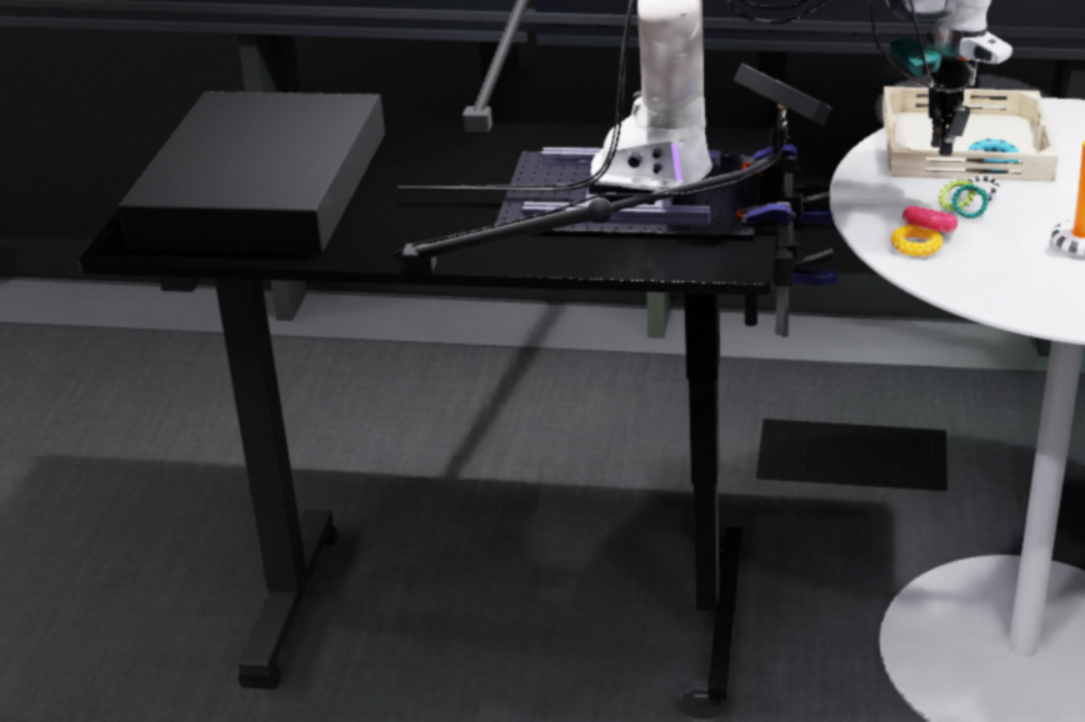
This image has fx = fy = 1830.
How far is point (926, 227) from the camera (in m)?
3.107
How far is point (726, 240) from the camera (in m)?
3.182
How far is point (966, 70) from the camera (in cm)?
310.2
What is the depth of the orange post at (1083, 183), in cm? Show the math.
Physical size ≈ 19.3 cm
Edge pixels: (1083, 142), (1083, 256)
Size in pixels = 256 - 142 = 114 px
Distance = focal length · physical size / size in pixels = 1830 · 19.3 / 114 = 309.8 cm
